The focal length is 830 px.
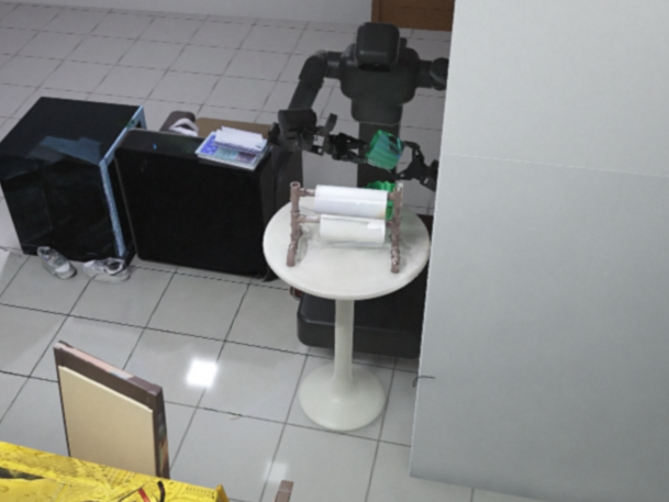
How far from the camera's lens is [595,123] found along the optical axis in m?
2.166

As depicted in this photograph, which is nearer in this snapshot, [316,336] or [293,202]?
[293,202]

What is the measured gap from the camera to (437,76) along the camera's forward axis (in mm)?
2959

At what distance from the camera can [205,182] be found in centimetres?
381.1

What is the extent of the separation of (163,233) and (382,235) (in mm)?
1595

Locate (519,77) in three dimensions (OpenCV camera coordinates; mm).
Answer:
(465, -438, 2123)

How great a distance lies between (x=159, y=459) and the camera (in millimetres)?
2421

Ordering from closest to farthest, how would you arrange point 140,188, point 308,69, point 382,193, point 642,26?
point 642,26
point 382,193
point 308,69
point 140,188

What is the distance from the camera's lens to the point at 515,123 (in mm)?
2210

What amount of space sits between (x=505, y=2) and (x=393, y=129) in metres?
1.329

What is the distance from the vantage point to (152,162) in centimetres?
381.1

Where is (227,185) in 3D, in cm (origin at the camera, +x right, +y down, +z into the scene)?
(-48.8, -30.2, 378.8)

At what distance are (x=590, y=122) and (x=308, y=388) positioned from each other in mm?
1895

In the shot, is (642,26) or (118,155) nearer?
(642,26)

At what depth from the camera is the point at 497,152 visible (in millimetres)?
2277

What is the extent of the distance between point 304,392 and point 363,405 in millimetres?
263

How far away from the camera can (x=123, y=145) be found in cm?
386.4

